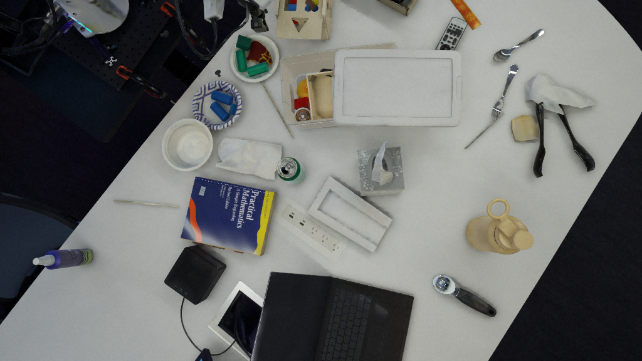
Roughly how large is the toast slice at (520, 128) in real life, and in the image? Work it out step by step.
Physical size ≈ 7.3 cm
Opposite edges: (511, 128), (539, 128)
Size in pixels = 539 − 511 = 28 px
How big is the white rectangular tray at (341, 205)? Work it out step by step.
Physical size ≈ 21.5 cm
Opposite edges: (317, 194), (383, 233)
Size in pixels = √((383 − 317)² + (233 − 194)²) = 77 px
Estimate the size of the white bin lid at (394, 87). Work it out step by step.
Physical size ≈ 33.7 cm
Opposite edges: (332, 87), (461, 89)
Size in pixels = √((461 − 332)² + (89 − 87)²) = 129 px
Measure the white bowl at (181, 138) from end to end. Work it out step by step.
Physical size ≈ 15.4 cm
Opposite edges: (168, 163), (206, 126)
Size in pixels = √((206 − 168)² + (163 − 126)²) = 53 px
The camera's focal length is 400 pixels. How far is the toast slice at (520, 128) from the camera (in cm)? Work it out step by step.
Distance from the camera = focal length × physical size / size in pixels = 400 × 7.3 / 28 = 104.3 cm
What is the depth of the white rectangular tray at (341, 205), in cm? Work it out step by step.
Distance from the camera = focal length × physical size / size in pixels = 400 × 21.5 / 77 = 111.7 cm
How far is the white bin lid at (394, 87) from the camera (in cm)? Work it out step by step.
Distance from the camera = focal length × physical size / size in pixels = 400 × 33.7 / 129 = 104.5 cm
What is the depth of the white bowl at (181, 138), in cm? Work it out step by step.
Distance from the camera = focal length × physical size / size in pixels = 400 × 15.4 / 53 = 116.2 cm
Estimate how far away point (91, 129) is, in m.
1.105
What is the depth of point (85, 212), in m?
2.037
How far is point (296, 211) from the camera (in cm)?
115.7
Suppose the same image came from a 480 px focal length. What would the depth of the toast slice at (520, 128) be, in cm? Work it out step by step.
Distance from the camera = focal length × physical size / size in pixels = 480 × 7.3 / 28 = 125.1 cm
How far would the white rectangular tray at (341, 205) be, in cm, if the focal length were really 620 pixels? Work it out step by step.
Distance from the camera = focal length × physical size / size in pixels = 620 × 21.5 / 77 = 173.1 cm
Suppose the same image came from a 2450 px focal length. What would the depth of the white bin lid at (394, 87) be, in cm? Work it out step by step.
Distance from the camera = focal length × physical size / size in pixels = 2450 × 33.7 / 129 = 640.0 cm
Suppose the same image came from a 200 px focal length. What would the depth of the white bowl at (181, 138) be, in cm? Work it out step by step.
Distance from the camera = focal length × physical size / size in pixels = 200 × 15.4 / 53 = 58.1 cm
